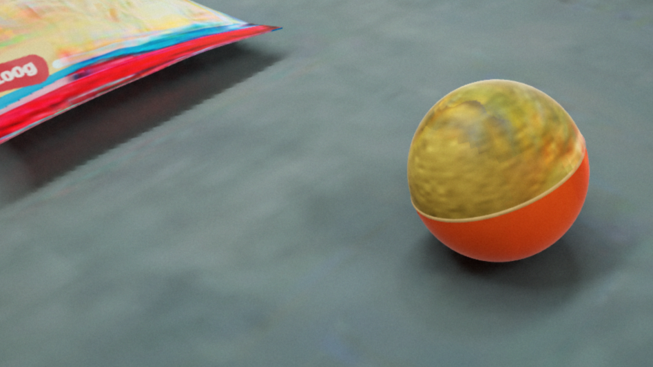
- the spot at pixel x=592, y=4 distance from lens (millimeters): 438
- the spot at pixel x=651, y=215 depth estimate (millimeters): 315
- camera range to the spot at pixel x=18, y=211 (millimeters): 347
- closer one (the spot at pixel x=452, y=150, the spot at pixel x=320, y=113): spot at pixel x=452, y=150
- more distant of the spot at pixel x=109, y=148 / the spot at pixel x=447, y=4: spot at pixel x=447, y=4
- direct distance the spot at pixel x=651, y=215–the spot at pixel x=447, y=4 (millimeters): 165
